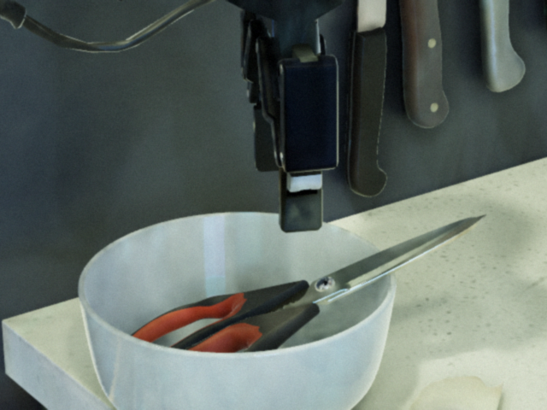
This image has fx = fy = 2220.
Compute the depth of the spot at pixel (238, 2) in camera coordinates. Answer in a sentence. The depth at the spot at pixel (238, 2) is 113 centimeters.
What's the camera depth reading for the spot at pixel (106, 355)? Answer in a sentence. The distance between the lens and the spot at pixel (106, 355) is 118 centimeters.
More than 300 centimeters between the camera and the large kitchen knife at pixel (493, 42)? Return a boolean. false
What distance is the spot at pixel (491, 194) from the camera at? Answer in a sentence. From the viewpoint of this photo, the spot at pixel (491, 194) is 149 centimeters away.
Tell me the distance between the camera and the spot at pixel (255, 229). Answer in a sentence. Measured from the camera, the spot at pixel (255, 229) is 130 centimeters away.
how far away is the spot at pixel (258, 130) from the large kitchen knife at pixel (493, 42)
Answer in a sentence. As the crow flies, the large kitchen knife at pixel (493, 42) to the spot at pixel (258, 130) is 28 centimeters.
